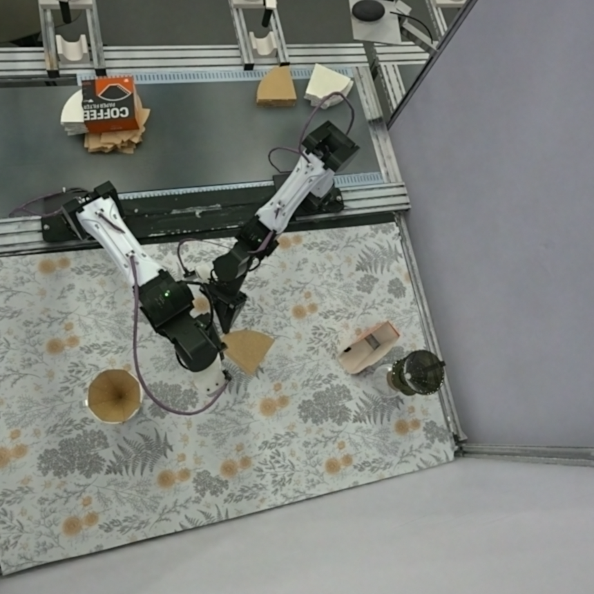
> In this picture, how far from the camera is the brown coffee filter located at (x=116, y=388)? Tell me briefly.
Roughly 1.04 m from the viewpoint.
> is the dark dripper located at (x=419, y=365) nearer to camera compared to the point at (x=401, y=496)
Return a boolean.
false
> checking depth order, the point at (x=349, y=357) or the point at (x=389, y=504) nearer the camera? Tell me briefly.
The point at (x=389, y=504), I think.
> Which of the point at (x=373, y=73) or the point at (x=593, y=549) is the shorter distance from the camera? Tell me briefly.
Pretty sure it's the point at (x=593, y=549).
